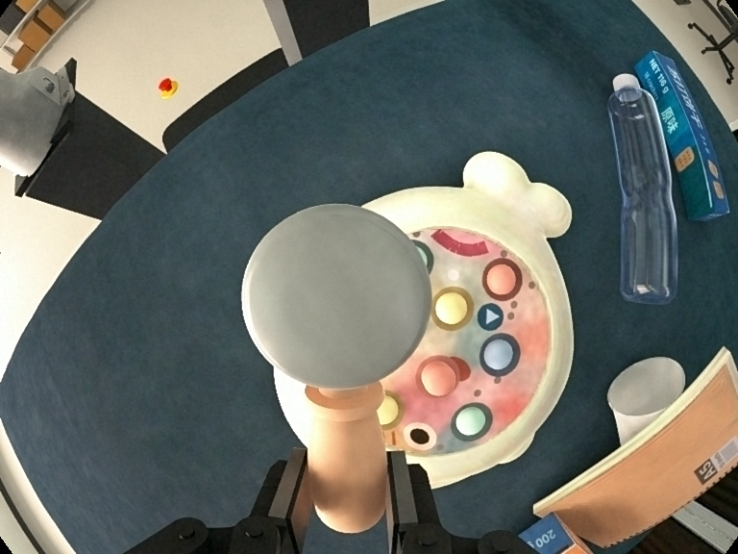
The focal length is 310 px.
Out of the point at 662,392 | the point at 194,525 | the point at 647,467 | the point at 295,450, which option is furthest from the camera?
the point at 662,392

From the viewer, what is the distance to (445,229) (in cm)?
17.6

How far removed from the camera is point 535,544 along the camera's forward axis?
16.4 cm

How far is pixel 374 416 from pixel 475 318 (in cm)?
10.4

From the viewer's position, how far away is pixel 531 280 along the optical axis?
0.17 meters

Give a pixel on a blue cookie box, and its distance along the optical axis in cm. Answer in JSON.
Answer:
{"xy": [679, 133], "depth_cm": 19.9}

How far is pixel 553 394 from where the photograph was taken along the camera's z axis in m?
0.17

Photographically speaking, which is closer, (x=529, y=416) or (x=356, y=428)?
(x=356, y=428)

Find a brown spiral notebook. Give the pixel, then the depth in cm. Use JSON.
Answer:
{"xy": [626, 502], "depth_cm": 15.7}

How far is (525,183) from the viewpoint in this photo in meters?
0.19

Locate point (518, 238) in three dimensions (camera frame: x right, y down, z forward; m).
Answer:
(0.091, -0.024, 0.174)

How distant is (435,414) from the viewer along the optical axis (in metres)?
0.17

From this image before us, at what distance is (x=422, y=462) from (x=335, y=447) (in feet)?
0.37

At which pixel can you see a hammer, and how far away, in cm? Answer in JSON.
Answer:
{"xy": [333, 321], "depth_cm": 4.9}

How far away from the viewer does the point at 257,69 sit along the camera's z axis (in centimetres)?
85.9

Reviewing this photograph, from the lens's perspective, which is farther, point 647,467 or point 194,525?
point 647,467

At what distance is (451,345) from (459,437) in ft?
0.19

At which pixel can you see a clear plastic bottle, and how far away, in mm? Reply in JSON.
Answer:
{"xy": [646, 193], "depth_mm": 178}

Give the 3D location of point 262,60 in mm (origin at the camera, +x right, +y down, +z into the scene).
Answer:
(-372, -760, 862)

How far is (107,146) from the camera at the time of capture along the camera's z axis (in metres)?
0.36

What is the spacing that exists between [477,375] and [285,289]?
153 mm
